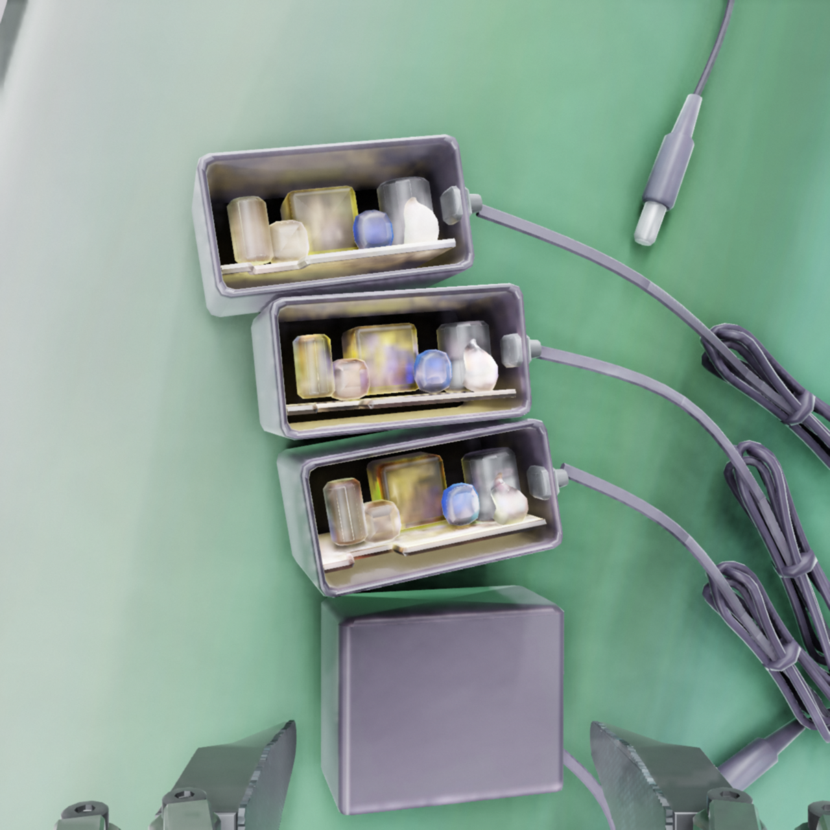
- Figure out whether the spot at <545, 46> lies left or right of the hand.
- Right
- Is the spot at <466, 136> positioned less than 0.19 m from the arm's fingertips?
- Yes
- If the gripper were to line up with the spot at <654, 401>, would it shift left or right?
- Right
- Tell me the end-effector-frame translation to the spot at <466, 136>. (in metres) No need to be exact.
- Right 0.01 m, up 0.13 m, forward 0.02 m
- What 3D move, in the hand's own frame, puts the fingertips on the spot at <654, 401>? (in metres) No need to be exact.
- Right 0.05 m, up 0.07 m, forward 0.04 m
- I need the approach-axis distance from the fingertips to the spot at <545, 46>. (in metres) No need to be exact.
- ~0.03 m
